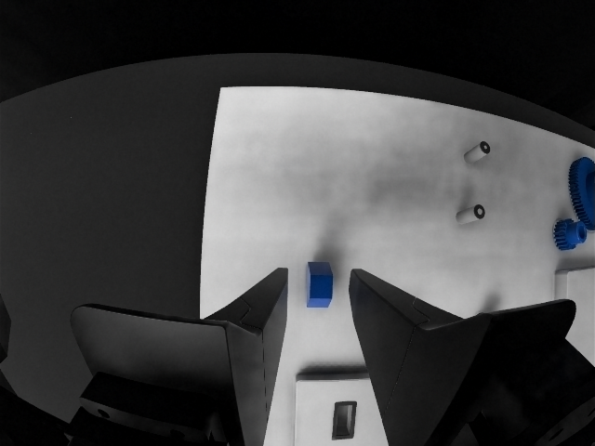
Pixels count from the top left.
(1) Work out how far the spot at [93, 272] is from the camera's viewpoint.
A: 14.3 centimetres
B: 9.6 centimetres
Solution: A
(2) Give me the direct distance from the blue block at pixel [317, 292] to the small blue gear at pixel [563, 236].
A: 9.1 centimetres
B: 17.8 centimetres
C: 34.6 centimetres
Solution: B
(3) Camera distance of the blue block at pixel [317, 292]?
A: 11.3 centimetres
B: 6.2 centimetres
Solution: A
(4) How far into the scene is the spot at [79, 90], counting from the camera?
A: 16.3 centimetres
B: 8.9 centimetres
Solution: A
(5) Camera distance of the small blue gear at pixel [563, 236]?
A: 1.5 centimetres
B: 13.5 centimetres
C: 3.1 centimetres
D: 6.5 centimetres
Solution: B
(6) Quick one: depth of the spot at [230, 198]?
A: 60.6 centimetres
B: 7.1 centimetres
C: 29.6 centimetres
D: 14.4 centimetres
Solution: D
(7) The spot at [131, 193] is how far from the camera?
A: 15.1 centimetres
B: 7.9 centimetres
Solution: A
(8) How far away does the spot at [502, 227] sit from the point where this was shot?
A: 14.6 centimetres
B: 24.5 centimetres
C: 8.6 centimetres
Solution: A
